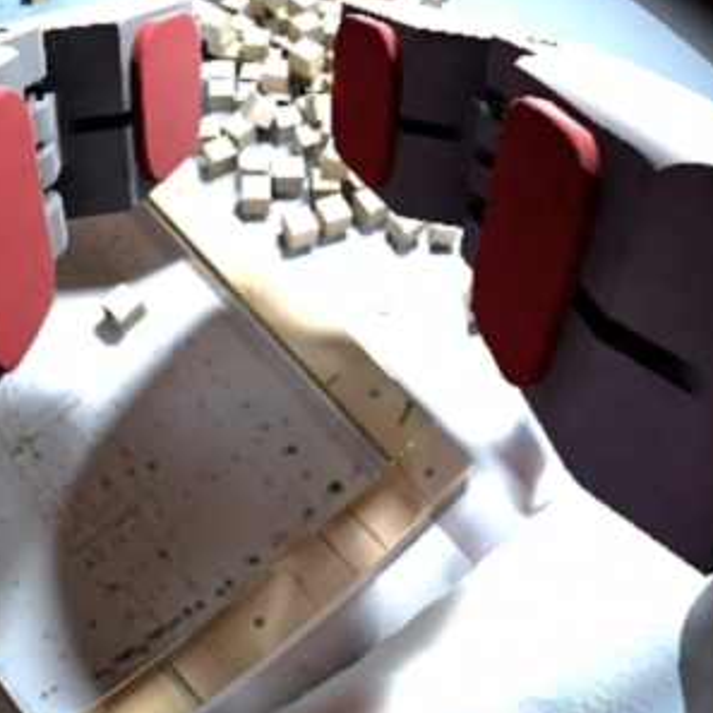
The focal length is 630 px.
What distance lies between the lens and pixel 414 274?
219mm

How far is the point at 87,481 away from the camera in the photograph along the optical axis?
17.8 cm

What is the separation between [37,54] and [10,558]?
0.505 ft

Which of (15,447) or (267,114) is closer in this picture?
(15,447)

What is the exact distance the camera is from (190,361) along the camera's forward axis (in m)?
0.196

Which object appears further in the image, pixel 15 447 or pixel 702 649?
pixel 15 447

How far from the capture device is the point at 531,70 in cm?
6.5

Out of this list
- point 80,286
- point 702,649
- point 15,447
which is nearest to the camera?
point 702,649

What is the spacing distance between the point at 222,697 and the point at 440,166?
0.154 meters

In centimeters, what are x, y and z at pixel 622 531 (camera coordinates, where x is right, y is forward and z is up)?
(7.6, 16.3, -4.9)

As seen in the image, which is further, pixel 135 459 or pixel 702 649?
pixel 135 459

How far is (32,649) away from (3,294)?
0.149 meters

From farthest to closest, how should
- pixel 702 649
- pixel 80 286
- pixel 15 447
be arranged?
pixel 80 286 > pixel 15 447 > pixel 702 649

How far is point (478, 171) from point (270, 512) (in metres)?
0.126

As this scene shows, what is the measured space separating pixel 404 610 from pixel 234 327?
106 millimetres

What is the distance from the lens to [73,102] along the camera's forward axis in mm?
87

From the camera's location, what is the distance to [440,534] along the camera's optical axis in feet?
0.622

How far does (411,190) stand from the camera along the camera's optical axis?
0.107 meters

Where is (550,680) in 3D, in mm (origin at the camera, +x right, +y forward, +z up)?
(51, 138, -80)

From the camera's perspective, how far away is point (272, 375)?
199 millimetres

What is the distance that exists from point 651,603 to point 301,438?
0.376 ft

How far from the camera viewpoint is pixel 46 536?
17.0 centimetres

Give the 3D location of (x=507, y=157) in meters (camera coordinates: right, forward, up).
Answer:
(0.018, 0.068, 0.022)
